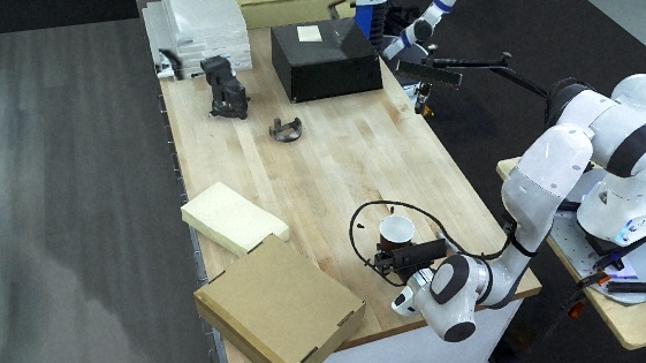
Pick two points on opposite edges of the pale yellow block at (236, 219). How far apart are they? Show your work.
Actual size ≈ 14.1 cm
Opposite edges: (221, 244), (248, 201)
Size in the image = √((248 − 221)² + (244 − 201)²) = 51 px
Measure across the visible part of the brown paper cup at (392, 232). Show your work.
Actual size ≈ 9.2 cm
Opposite edges: (380, 237), (414, 225)
Size in the image = √((414 − 380)² + (237 − 225)²) = 36 px
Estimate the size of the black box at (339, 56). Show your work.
Actual size ≈ 37.2 cm
Opposite edges: (273, 66), (377, 51)
Size in the image = √((377 − 273)² + (66 − 51)²) = 105 px
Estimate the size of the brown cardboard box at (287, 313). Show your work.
Actual size ≈ 31.3 cm
Opposite edges: (232, 263), (331, 352)
Size in the image = √((331 − 232)² + (352 − 263)²) = 133 px
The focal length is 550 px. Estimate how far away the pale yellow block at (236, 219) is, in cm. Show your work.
Distance = focal length × actual size / size in the image = 550 × 14.1 / 51 = 152.1 cm
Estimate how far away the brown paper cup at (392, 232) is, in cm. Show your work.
Distance = focal length × actual size / size in the image = 550 × 9.2 / 36 = 140.6 cm
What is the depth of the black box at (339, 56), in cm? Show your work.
Distance = focal length × actual size / size in the image = 550 × 37.2 / 105 = 194.9 cm
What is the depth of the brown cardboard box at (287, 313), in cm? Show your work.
Distance = focal length × actual size / size in the image = 550 × 31.3 / 133 = 129.4 cm
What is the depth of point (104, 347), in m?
2.18
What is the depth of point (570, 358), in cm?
226.3
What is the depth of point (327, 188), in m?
1.60
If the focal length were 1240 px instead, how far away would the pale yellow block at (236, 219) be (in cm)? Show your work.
Distance = focal length × actual size / size in the image = 1240 × 14.1 / 51 = 342.8 cm
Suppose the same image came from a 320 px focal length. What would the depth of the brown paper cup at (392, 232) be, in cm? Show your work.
Distance = focal length × actual size / size in the image = 320 × 9.2 / 36 = 81.8 cm
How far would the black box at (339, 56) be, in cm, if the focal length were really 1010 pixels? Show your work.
Distance = focal length × actual size / size in the image = 1010 × 37.2 / 105 = 357.8 cm
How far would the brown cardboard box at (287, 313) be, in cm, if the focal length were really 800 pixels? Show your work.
Distance = focal length × actual size / size in the image = 800 × 31.3 / 133 = 188.3 cm
